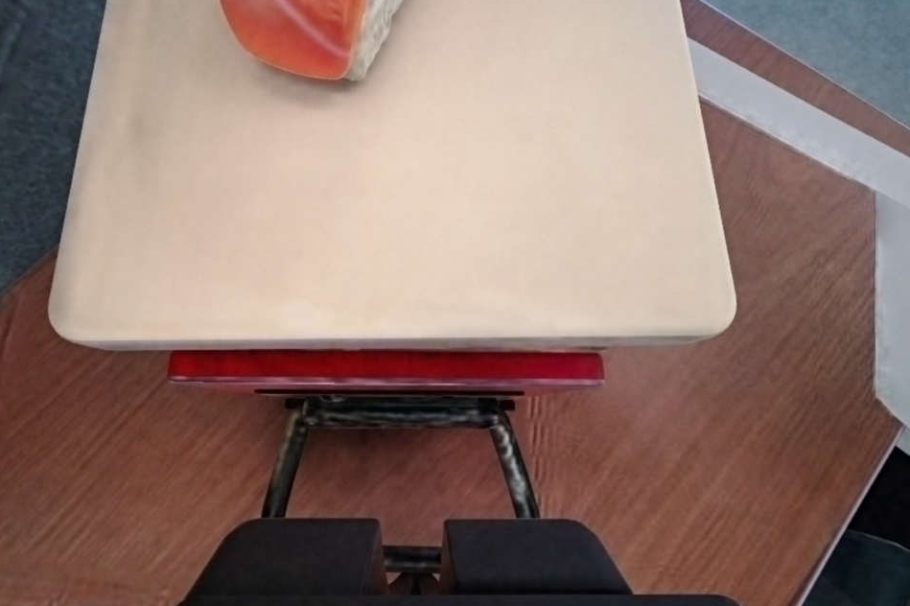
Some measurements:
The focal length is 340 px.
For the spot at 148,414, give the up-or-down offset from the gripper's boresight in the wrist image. You need 4.8 centimeters up.
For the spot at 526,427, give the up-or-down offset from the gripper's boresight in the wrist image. You need 4.3 centimeters up.
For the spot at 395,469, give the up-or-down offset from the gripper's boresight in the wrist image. You need 2.6 centimeters up.
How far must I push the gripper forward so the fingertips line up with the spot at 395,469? About 3.3 centimeters, forward only.
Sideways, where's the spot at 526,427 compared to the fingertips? 5.3 centimeters to the right, roughly.
